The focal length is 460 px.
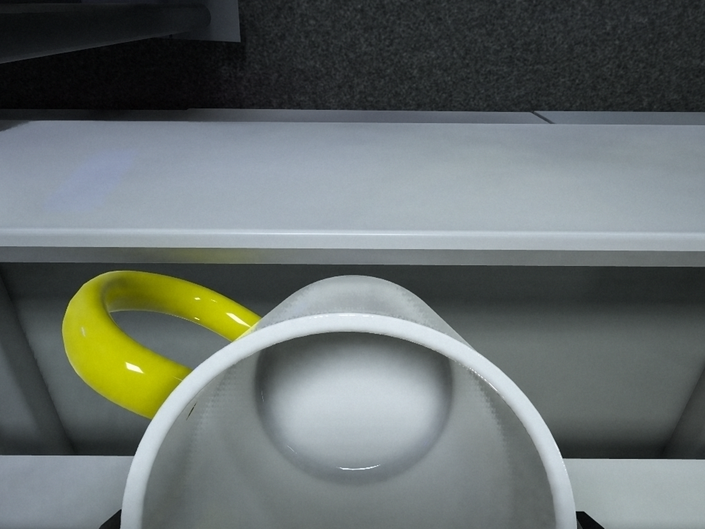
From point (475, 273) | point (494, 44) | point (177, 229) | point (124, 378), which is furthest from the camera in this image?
point (494, 44)

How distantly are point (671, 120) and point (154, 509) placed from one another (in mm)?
906

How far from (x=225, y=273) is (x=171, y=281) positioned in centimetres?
14.9

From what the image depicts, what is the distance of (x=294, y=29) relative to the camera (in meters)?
0.855

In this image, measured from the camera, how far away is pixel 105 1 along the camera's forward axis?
784 mm

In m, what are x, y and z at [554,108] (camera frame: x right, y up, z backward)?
(0.402, 0.312, -0.922)

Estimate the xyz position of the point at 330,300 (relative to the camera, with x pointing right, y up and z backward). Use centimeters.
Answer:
(-0.5, -0.8, -10.3)

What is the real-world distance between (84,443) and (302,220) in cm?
34.0

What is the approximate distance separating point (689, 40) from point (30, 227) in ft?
3.621

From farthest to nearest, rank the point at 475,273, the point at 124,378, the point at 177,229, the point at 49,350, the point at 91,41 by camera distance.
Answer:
the point at 91,41 → the point at 49,350 → the point at 475,273 → the point at 177,229 → the point at 124,378

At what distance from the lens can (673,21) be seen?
84.8 centimetres

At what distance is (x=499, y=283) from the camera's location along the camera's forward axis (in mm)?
298

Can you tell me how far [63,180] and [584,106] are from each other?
980 mm

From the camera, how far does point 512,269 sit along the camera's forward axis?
293 millimetres

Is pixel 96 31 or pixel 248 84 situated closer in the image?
pixel 96 31

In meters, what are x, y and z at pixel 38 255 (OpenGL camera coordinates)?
(-0.100, 0.003, -0.147)

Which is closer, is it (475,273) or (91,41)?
(475,273)

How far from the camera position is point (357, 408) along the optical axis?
0.175 meters

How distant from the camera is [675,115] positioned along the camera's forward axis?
2.573 feet

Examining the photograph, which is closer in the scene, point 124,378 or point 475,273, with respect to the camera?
point 124,378

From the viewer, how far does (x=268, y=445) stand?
16.7 centimetres

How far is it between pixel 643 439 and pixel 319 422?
0.321 metres

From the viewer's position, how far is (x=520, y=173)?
7.39 inches
